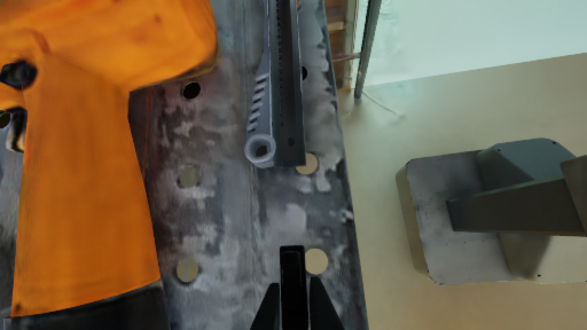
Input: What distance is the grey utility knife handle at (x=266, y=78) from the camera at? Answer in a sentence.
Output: The grey utility knife handle at (x=266, y=78) sits about 14.1 cm away.
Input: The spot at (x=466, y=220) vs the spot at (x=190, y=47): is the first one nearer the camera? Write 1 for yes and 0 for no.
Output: 0
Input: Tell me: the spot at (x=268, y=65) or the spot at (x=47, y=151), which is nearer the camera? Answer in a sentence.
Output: That's the spot at (x=47, y=151).
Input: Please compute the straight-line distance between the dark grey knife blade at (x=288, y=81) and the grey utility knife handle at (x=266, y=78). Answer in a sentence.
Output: It's about 1.3 cm.
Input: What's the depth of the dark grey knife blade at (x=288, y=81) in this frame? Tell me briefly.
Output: Depth: 13.9 cm.
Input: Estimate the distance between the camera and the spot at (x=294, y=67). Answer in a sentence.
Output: It's about 13.9 cm away.
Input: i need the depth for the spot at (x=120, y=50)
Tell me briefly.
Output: About 11.8 cm.
